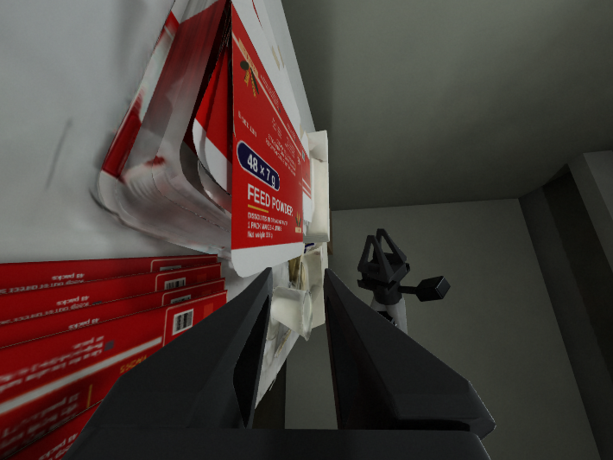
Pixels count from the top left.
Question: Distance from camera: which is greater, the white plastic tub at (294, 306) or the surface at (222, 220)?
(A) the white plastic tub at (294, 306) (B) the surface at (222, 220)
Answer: (A) the white plastic tub at (294, 306)

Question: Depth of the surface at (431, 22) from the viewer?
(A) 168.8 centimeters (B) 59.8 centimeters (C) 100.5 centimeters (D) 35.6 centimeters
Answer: (C) 100.5 centimeters

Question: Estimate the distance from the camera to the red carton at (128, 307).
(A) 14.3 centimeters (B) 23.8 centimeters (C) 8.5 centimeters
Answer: (A) 14.3 centimeters

